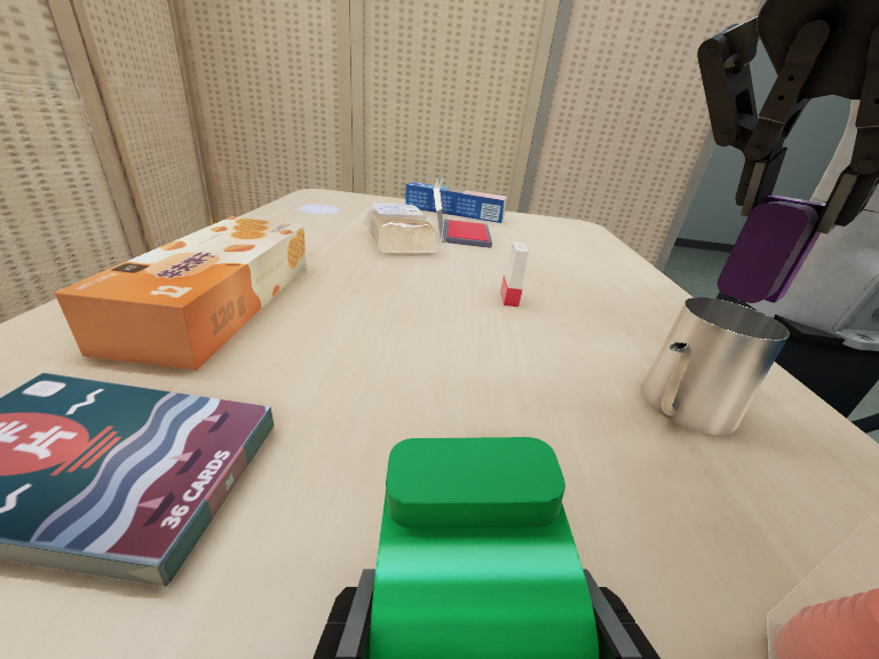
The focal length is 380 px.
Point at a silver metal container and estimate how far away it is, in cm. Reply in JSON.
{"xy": [720, 362], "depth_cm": 25.8}
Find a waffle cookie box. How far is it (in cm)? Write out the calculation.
Location: (238, 272)
Opposite edges: (80, 350), (305, 254)
Apparent size = √((305 − 80)² + (350 − 254)²) = 245 px
Physical size ≈ 22.3 cm
Distance from the camera = focal length × physical size ÷ apparent size = 380 × 22.3 ÷ 245 = 34.6 cm
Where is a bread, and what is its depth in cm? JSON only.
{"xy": [414, 236], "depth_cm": 54.3}
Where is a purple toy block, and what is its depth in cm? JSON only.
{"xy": [745, 275], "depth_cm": 24.2}
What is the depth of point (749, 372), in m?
0.255
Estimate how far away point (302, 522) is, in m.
0.190
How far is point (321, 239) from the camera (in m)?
0.576
